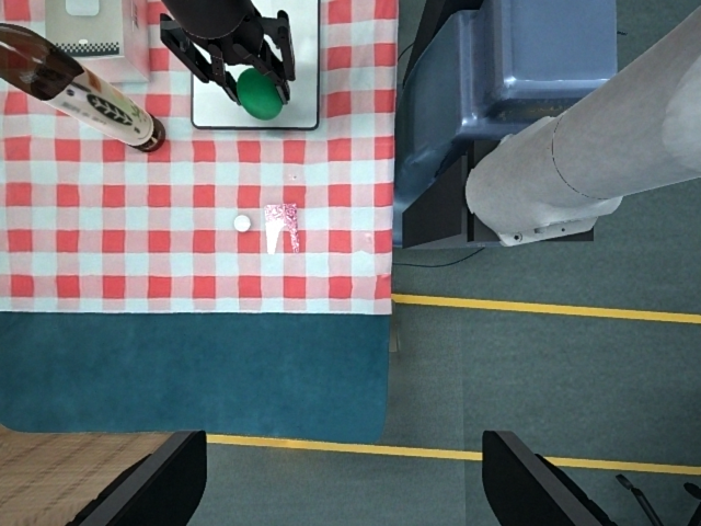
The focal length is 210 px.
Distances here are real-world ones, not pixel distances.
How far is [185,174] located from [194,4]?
0.27 metres

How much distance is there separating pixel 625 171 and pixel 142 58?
67.8cm

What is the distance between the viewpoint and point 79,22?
13.08 inches

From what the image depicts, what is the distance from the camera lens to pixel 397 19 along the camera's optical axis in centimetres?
36.9

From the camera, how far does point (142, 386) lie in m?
0.38

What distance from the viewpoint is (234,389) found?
0.38 metres

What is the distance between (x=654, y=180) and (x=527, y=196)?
0.10 m

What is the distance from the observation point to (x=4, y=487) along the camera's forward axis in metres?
0.41

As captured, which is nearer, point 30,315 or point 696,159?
point 696,159

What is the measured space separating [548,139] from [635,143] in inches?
3.06

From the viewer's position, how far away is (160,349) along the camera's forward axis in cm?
37.9

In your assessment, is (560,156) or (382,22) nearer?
(560,156)

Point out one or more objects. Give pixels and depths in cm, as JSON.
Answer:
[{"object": "brown bottle", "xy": [77, 93], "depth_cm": 25.9}, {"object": "green ball", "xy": [267, 101], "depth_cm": 30.0}]

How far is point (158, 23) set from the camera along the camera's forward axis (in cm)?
37.6

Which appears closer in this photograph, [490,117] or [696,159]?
[696,159]

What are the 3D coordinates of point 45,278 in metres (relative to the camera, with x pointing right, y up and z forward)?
(-0.540, -0.028, 0.375)

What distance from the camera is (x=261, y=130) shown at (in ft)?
1.24

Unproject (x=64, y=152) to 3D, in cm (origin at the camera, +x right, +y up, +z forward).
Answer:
(-50.9, 19.6, 37.6)
